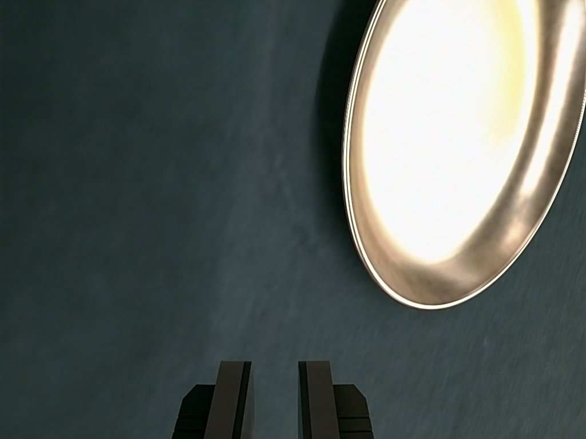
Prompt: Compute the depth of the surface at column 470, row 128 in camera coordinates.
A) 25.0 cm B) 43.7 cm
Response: A

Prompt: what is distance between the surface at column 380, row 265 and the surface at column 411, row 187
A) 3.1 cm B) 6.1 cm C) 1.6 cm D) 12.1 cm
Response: A

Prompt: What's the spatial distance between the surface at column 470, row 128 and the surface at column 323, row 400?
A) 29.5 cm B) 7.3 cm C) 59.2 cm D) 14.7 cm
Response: D

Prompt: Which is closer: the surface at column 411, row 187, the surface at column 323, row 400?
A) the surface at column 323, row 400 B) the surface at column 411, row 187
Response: A

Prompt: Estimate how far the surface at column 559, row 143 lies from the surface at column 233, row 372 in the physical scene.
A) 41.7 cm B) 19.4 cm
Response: B

